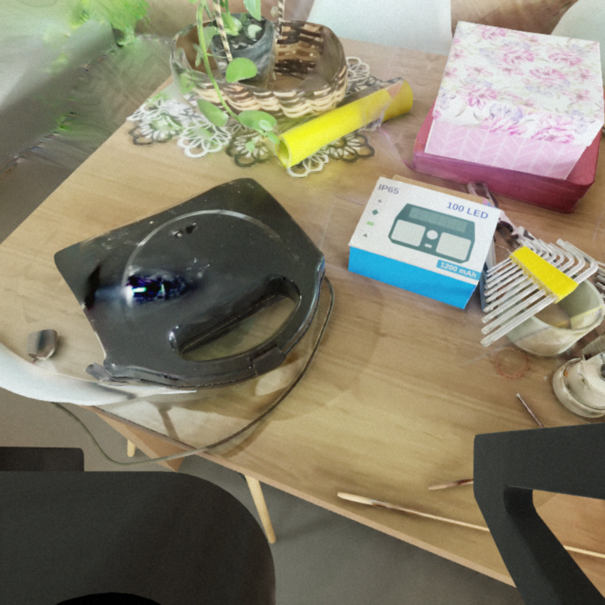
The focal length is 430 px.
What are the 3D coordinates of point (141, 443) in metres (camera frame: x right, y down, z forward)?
(-0.337, 0.296, 0.898)

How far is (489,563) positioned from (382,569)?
751mm

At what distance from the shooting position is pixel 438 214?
0.470 metres

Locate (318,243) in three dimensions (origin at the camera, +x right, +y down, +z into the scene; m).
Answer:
(0.021, -0.075, 0.545)

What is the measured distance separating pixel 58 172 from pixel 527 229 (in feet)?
5.894

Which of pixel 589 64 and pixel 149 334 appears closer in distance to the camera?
pixel 149 334

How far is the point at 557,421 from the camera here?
1.375 ft

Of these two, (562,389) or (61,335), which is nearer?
(562,389)

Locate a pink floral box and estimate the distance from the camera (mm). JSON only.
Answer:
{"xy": [487, 142], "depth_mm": 528}

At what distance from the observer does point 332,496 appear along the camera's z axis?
383 millimetres

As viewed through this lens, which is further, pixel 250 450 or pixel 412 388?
pixel 412 388

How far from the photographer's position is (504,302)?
46.8cm

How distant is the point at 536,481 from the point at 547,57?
634mm

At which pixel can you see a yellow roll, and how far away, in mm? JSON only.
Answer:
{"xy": [387, 100], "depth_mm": 654}

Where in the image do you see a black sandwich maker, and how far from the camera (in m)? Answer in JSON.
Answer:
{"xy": [197, 249], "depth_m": 0.433}

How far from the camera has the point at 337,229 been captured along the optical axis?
0.558 metres

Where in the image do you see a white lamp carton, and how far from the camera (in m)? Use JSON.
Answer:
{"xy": [432, 231], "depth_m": 0.463}

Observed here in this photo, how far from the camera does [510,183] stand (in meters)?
0.572

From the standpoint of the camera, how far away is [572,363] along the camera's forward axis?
0.433 metres

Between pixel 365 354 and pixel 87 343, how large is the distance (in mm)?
302

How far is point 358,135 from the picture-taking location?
2.168 ft

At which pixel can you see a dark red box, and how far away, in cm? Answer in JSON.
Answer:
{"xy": [446, 171], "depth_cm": 59.8}
